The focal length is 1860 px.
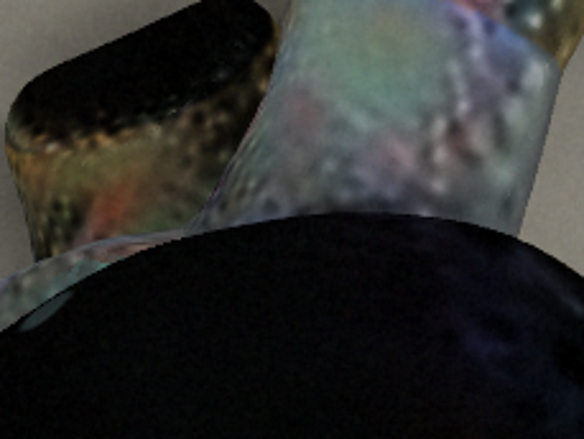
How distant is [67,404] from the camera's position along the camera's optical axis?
144 millimetres

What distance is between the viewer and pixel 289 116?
19.3 centimetres

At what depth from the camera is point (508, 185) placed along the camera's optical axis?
19.3cm

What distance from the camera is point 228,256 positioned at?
154mm

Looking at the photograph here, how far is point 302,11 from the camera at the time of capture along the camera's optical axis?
0.651 ft

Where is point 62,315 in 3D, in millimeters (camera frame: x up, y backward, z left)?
(-8, -154, 19)

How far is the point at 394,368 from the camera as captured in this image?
5.50 inches

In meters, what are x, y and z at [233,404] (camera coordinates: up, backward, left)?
(-0.014, -0.139, 0.004)

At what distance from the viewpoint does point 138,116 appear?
23.4 cm

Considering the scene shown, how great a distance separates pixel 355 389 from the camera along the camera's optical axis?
13.8cm

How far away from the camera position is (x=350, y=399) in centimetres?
13.8

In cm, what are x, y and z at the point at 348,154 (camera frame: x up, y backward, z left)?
(0.7, -18.7, -0.6)
